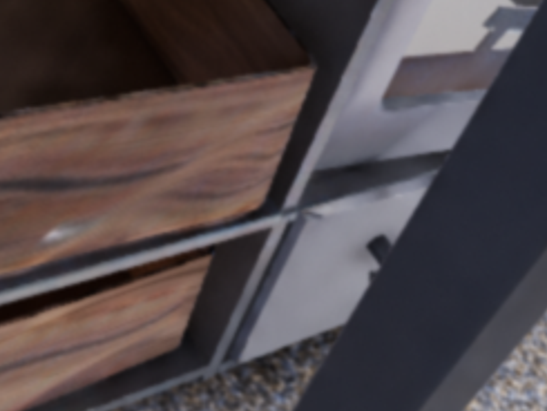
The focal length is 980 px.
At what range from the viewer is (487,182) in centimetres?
22.8

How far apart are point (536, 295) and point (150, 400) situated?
0.470 m

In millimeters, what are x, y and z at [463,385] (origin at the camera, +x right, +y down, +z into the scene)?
(55, 52, 276)

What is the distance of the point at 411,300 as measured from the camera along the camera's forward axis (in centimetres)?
26.0

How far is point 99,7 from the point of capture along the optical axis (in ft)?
2.098

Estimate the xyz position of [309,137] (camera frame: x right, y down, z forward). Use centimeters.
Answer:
(2.0, -3.6, 53.5)

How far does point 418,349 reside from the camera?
10.31 inches

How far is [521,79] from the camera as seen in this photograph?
0.701 feet

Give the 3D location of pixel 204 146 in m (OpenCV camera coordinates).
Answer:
(-0.033, -0.029, 0.491)

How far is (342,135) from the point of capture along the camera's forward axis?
1.901 ft

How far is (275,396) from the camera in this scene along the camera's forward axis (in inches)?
27.95

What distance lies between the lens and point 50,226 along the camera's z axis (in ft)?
1.558

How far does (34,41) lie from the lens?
1.967ft
